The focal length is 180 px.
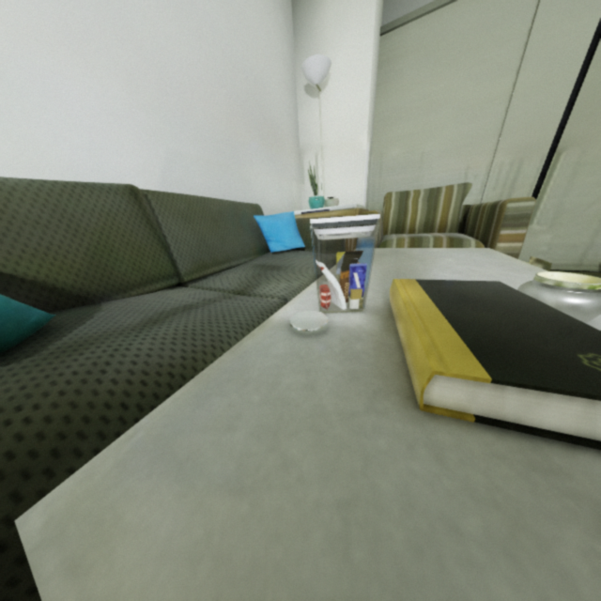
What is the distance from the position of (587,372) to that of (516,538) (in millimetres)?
123

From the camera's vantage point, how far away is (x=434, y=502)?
0.363 feet

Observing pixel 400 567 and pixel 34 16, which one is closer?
pixel 400 567

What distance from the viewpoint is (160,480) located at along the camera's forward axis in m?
0.13

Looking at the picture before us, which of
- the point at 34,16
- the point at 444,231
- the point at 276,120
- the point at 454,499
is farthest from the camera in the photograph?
the point at 276,120

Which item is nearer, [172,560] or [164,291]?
[172,560]

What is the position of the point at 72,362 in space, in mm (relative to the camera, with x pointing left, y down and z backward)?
(341, 92, -274)

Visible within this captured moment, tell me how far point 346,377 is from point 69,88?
4.087 ft

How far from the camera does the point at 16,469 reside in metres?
0.17

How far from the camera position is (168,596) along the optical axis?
88mm

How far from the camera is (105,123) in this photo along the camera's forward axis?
28.01 inches

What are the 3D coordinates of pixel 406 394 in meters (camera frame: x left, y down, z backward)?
(-0.103, 0.092, -0.178)

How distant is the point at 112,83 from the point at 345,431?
1.35 metres

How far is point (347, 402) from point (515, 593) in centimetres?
11.1

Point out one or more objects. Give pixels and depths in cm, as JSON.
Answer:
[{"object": "clear container", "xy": [351, 277], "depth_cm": 30.4}, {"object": "round disc", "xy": [304, 320], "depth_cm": 30.0}]

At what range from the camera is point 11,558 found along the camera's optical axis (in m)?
0.16

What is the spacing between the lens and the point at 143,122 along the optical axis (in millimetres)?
810

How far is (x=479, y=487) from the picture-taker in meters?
0.12
